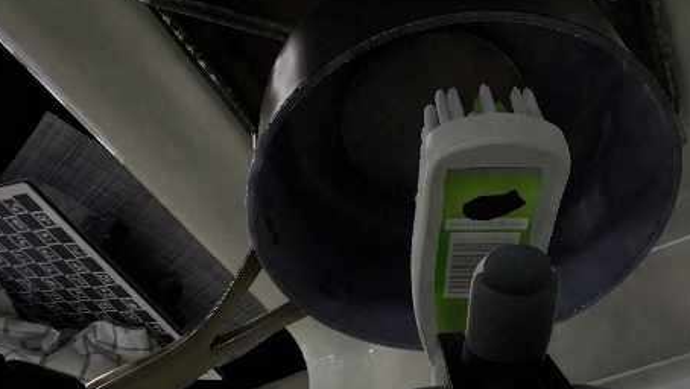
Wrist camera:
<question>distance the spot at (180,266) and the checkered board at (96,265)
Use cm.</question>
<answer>10.1 cm</answer>
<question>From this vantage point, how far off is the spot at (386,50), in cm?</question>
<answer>26.4 cm</answer>
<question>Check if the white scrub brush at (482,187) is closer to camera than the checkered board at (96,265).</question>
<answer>Yes</answer>
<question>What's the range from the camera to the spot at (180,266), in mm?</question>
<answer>640 mm</answer>
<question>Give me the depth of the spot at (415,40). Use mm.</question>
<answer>261 mm</answer>
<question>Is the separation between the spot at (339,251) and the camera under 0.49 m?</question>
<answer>Yes</answer>
